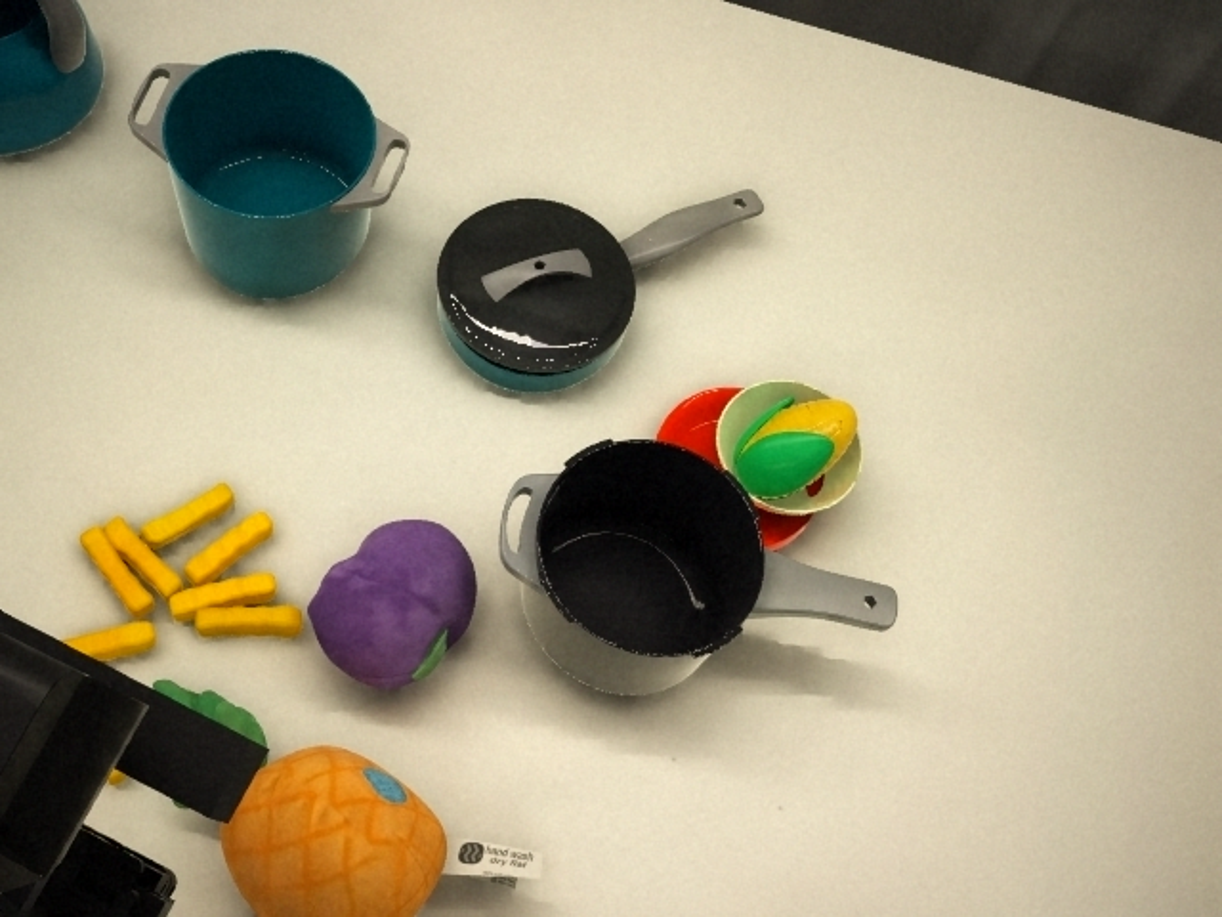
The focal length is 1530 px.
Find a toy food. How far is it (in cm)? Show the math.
Location: (778, 451)
Edge pixels: (769, 409), (820, 477)
Apparent size = √((820 − 769)² + (477 − 409)²) = 85 px
True size ≈ 4.5 cm
Distance from the camera = focal length × true size / apparent size = 1530 × 4.5 / 85 = 81.0 cm
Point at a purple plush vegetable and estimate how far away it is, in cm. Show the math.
Location: (421, 562)
Edge pixels: (336, 664), (459, 540)
Apparent size = √((459 − 336)² + (664 − 540)²) = 175 px
True size ≈ 8.5 cm
Distance from the camera = focal length × true size / apparent size = 1530 × 8.5 / 175 = 74.3 cm
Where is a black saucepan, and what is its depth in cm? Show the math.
Location: (625, 614)
Edge pixels: (662, 441), (717, 649)
Apparent size = √((717 − 662)² + (649 − 441)²) = 215 px
True size ≈ 11.0 cm
Distance from the camera = focal length × true size / apparent size = 1530 × 11.0 / 215 = 78.3 cm
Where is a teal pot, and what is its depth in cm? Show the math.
Location: (252, 199)
Edge pixels: (165, 63), (356, 254)
Apparent size = √((356 − 165)² + (254 − 63)²) = 270 px
True size ≈ 14.3 cm
Distance from the camera = focal length × true size / apparent size = 1530 × 14.3 / 270 = 81.0 cm
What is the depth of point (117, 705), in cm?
39.1
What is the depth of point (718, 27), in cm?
101.0
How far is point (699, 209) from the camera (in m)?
0.902
